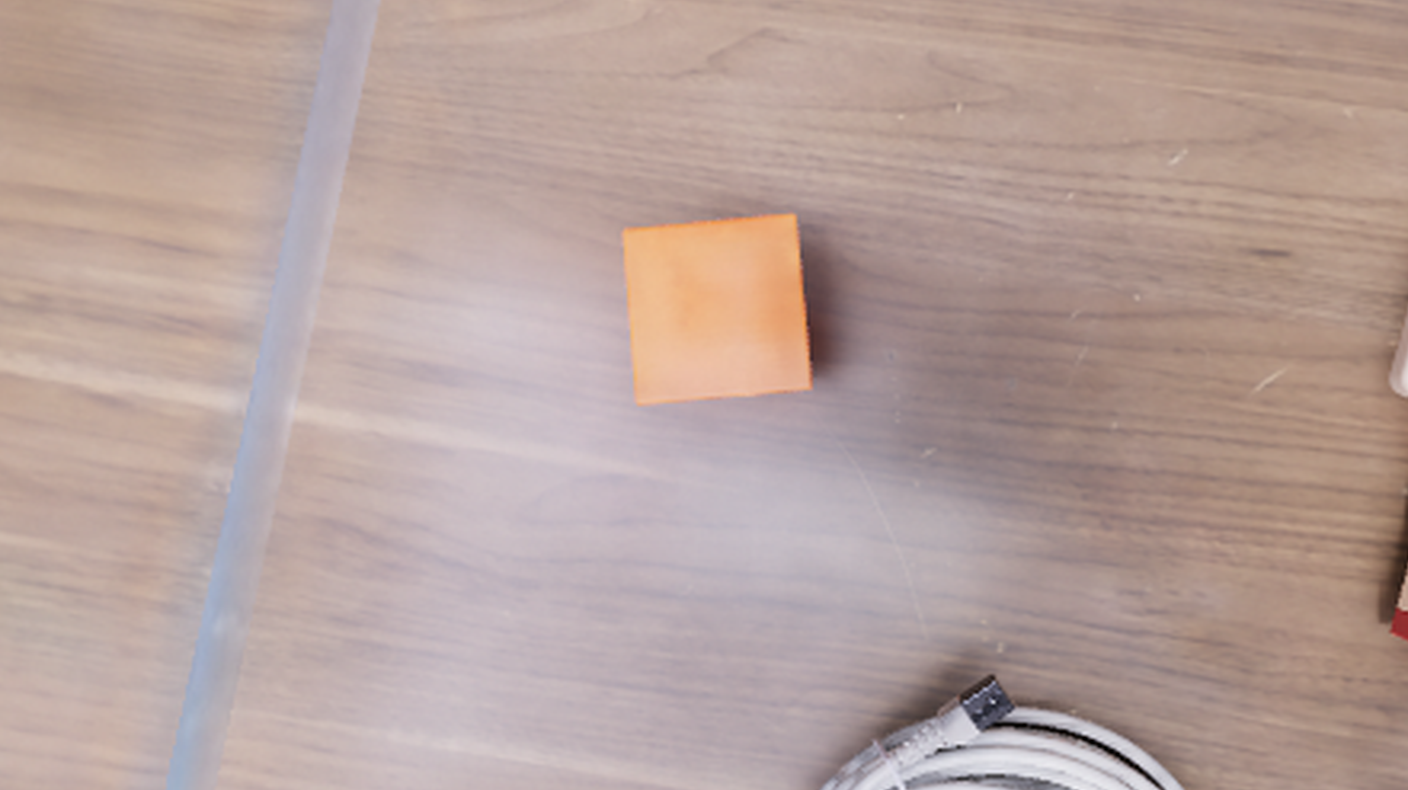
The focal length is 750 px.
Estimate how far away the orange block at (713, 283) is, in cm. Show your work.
Actual span ≈ 5.3 cm
Opposite edges: (708, 221), (724, 396)
Apparent span = sqrt((724 - 708)^2 + (396 - 221)^2) = 176 px
Distance from the camera = focal length * actual span / apparent span = 750 * 5.3 / 176 = 22.6 cm
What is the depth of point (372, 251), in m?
0.283
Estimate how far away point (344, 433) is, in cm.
27.9
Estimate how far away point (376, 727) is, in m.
0.271
